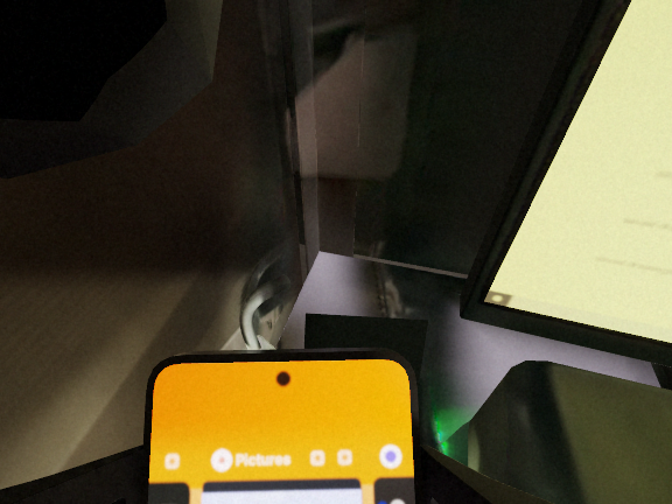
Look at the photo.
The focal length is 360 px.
Input: Pixel (399,434) and pixel (41,64): which of them is farther from the lens?
[A] pixel (399,434)
[B] pixel (41,64)
Output: [A]
Input: Give me the depth of pixel (308,453).
[A] 3.2 centimeters
[B] 5.7 centimeters
[C] 10.1 centimeters
Output: [C]
Input: is pixel (593,312) closer than 7.9 centimeters to the camera
[A] No
[B] Yes
Output: [A]
Input: So how far away from us is pixel (205,386) in this picture?
[A] 5.3 centimeters
[B] 10.4 centimeters
Output: [B]
Input: Find the distance between pixel (593,93) and the camera.
[A] 30.9 centimeters
[B] 12.0 centimeters
[C] 19.2 centimeters
Output: [B]
